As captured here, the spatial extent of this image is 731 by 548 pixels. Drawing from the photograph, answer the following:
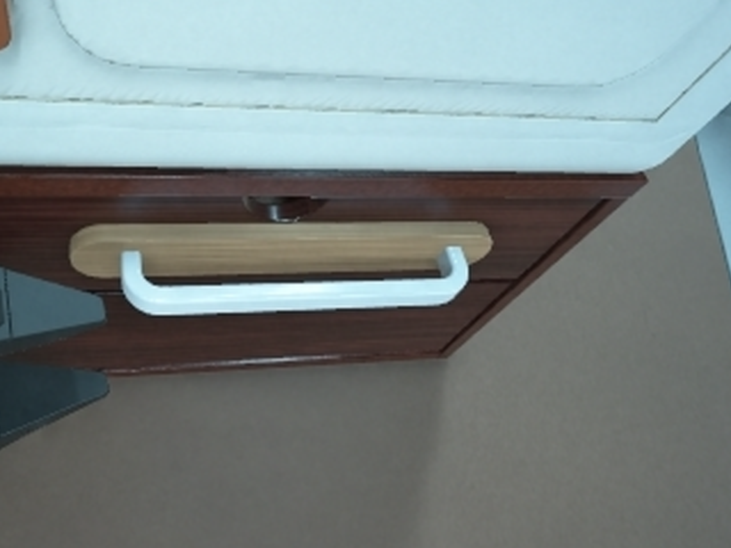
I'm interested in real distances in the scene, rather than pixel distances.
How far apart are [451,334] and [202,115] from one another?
29.5 cm

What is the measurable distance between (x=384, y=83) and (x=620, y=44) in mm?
78

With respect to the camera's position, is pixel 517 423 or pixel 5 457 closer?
pixel 5 457

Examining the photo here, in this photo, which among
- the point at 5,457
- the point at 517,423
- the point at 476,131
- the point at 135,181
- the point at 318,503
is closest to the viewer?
the point at 135,181

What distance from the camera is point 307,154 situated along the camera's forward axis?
239 mm

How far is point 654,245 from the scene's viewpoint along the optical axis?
2.132 ft

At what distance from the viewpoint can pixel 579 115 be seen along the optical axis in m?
0.265

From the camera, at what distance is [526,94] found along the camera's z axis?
0.245 meters

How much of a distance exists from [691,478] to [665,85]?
0.358 m

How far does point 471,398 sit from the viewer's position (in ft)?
1.590

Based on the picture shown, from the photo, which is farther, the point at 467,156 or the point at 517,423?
the point at 517,423

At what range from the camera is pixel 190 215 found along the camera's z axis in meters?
0.266

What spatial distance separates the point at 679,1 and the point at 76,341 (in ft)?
1.035

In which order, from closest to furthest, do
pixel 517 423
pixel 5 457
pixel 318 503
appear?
pixel 5 457 → pixel 318 503 → pixel 517 423

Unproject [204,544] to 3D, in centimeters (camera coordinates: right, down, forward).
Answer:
(-9.8, 16.5, 35.8)

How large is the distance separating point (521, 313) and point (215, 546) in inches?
12.33

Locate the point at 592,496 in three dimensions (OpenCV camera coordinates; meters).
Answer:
(0.153, 0.158, 0.477)

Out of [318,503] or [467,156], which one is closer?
[467,156]

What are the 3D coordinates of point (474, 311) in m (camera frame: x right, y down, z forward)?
(0.067, 0.025, 0.433)

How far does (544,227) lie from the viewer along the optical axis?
35.5cm

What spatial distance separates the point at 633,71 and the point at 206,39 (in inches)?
6.05

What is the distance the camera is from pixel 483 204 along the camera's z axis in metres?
0.320

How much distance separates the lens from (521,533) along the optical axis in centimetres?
44.1
